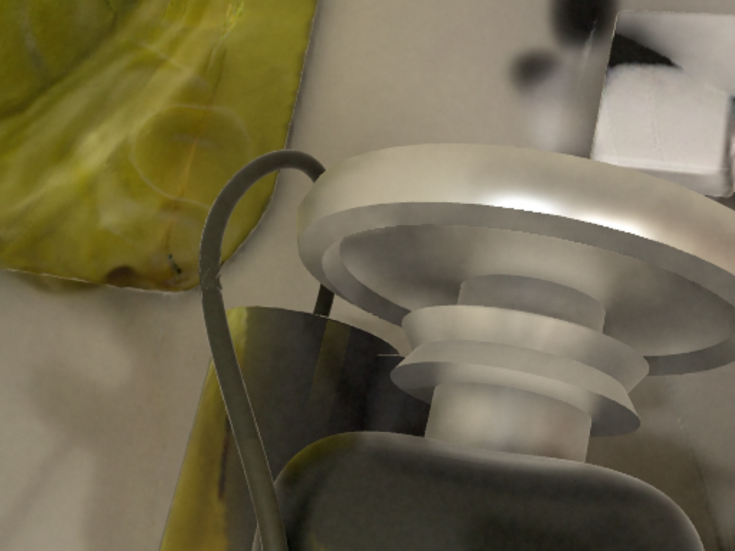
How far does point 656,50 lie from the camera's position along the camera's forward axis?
1.433ft

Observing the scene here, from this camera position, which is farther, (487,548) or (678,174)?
(678,174)

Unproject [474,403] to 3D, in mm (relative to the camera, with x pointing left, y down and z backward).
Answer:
(-22, 26, -249)

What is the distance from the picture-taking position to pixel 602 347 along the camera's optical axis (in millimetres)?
246

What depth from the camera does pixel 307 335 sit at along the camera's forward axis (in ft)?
1.09

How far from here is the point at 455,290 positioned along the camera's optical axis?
0.906 ft

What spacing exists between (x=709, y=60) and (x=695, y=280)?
220mm

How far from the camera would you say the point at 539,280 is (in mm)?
256

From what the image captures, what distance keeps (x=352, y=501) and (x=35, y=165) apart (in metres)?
0.29

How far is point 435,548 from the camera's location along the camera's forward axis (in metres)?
0.22

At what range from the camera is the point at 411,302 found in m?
0.30

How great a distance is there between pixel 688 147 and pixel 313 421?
0.577 ft

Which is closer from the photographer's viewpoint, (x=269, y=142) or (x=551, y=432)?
(x=551, y=432)

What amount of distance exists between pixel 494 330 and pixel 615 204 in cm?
3.9

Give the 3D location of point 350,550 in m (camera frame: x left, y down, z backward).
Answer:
(0.003, 0.050, -0.226)

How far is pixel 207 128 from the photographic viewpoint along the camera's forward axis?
0.49 m
